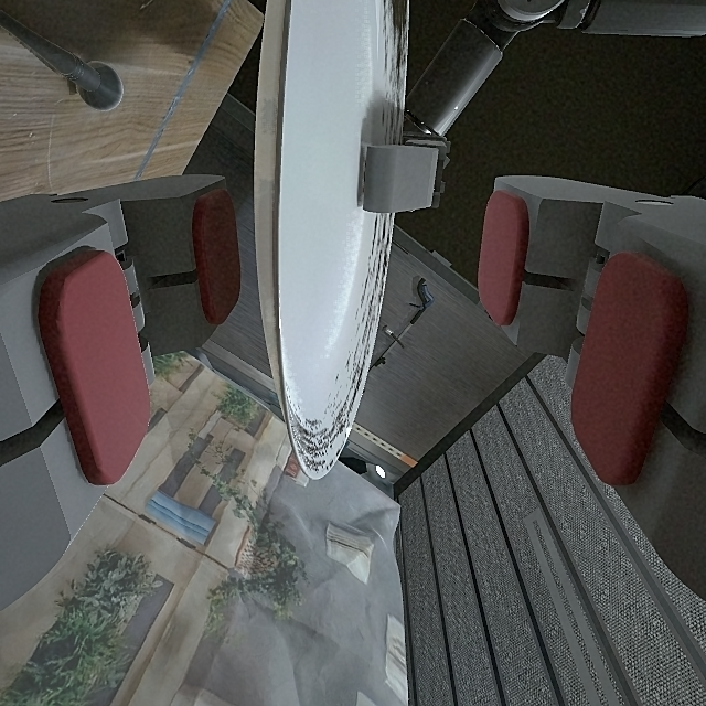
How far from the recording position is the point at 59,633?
2.040 ft

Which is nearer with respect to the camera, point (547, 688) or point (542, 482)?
point (547, 688)

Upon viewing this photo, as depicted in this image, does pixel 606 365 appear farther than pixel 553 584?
No

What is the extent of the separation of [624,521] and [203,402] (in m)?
1.324

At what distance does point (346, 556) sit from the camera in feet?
3.318

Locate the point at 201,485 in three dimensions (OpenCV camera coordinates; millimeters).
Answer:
(-294, 258, 933)

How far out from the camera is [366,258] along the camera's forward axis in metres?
0.316

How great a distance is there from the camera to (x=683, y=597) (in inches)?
49.27

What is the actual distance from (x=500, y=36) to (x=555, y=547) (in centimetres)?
160.4

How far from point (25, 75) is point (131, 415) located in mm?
378

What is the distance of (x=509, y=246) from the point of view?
11.1cm

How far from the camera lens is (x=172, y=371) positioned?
112.6 cm

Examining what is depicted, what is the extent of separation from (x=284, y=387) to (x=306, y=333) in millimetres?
78

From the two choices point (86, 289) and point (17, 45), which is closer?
point (86, 289)

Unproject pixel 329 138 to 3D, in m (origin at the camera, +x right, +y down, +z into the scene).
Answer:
(-0.009, -0.084, 0.189)

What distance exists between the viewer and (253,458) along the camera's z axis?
42.48 inches

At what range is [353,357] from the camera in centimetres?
29.3
